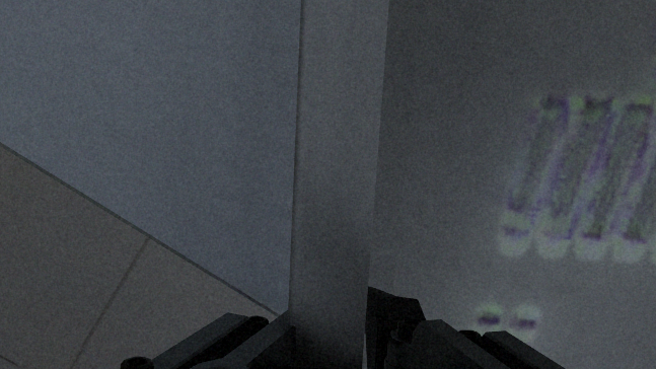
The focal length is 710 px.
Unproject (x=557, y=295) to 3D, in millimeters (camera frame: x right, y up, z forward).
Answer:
(146, -70, 459)

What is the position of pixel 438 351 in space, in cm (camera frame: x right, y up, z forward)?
(2.2, -3.3, 14.4)

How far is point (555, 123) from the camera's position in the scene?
42.3cm

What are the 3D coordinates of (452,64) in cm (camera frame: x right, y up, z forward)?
(7.3, 7.0, 41.3)

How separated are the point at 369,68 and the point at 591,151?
0.34 m

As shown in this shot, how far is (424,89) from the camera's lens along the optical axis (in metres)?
0.42

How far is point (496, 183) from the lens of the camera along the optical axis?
436 millimetres

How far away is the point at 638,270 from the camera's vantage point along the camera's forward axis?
45.2cm

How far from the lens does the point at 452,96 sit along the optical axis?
419 millimetres

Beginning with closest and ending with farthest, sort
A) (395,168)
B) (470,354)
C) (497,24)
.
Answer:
1. (470,354)
2. (497,24)
3. (395,168)

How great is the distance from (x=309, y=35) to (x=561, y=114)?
32.8cm

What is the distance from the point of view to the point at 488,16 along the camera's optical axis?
1.325 feet

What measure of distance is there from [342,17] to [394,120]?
0.30 meters

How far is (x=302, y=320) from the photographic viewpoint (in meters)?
0.14

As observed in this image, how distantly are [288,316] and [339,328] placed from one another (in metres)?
0.01

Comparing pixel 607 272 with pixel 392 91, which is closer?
pixel 392 91

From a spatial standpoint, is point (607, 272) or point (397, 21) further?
point (607, 272)

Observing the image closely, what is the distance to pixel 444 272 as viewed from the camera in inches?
17.91

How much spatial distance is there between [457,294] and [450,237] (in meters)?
0.04

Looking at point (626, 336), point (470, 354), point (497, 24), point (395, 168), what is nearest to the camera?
point (470, 354)

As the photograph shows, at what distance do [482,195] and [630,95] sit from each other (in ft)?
0.34

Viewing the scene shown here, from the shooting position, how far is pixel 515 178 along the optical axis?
435mm

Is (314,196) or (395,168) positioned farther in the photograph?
(395,168)
